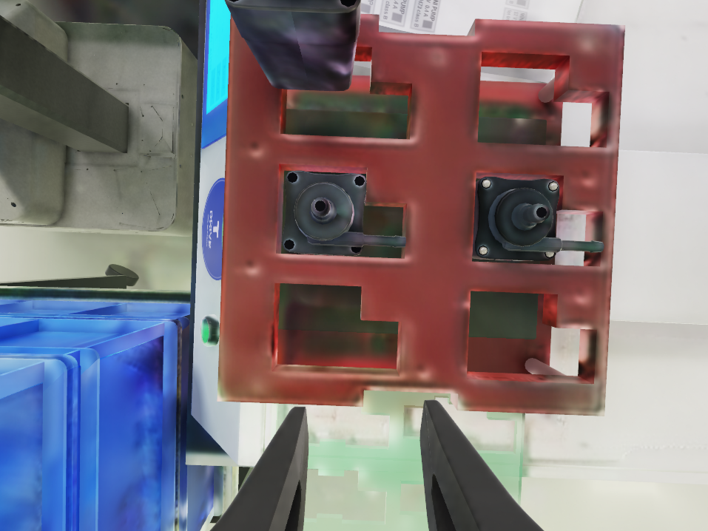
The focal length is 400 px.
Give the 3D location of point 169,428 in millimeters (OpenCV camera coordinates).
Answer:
(-211, 186, 453)

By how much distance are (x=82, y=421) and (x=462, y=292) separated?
0.309 meters

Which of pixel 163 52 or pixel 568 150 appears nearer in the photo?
pixel 568 150

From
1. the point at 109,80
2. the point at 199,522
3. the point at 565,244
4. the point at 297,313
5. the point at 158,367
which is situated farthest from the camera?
the point at 109,80

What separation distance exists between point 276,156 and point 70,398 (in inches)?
9.24

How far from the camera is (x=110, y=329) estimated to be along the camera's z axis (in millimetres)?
452

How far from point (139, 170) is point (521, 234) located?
1011 millimetres

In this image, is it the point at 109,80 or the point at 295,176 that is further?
the point at 109,80

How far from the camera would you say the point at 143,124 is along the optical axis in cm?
97.6

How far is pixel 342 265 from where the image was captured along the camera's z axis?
8.11 inches

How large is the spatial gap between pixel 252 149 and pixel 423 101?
3.58 inches

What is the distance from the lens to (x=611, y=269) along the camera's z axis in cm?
20.6

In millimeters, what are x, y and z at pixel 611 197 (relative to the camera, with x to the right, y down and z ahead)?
(133, -35, 206)

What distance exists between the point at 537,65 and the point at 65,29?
1.194m

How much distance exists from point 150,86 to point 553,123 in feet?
3.298

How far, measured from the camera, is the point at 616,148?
0.206 metres

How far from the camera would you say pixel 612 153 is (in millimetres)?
206

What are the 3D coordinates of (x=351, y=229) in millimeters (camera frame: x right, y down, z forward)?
(-2, -18, 206)

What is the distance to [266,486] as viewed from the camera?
6.6 cm

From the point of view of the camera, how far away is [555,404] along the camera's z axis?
207mm

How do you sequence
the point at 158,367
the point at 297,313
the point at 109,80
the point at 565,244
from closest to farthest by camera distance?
the point at 565,244 < the point at 297,313 < the point at 158,367 < the point at 109,80

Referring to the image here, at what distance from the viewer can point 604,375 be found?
207mm

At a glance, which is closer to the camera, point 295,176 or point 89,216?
point 295,176
